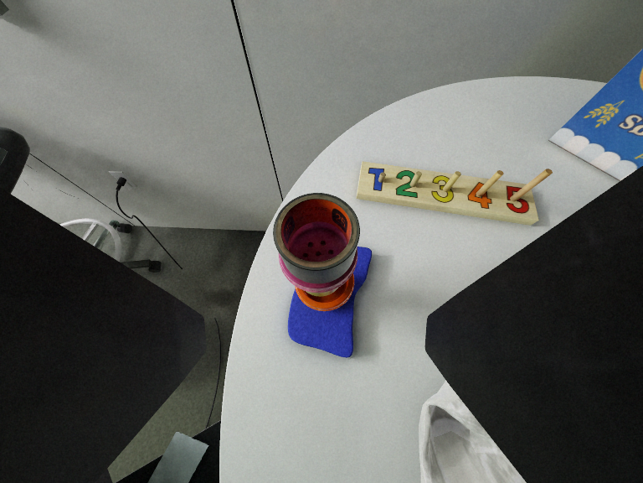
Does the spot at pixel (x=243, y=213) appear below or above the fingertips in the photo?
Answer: above
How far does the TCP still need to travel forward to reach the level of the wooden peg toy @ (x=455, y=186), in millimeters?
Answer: 242 millimeters
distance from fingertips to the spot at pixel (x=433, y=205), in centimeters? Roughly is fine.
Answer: 27 centimeters
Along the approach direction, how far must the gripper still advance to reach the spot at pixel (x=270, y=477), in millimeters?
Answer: 93 millimeters
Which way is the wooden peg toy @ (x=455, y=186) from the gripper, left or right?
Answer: right
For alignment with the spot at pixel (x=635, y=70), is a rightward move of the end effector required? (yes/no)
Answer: yes
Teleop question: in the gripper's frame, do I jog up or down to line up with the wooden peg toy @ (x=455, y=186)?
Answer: up
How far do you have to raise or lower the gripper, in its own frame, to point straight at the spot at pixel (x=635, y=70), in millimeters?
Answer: up: 184 millimeters
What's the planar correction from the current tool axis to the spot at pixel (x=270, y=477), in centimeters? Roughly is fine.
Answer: left: 4 centimeters, then down: 18 centimeters
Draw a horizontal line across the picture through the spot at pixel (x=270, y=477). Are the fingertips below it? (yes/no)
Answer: no
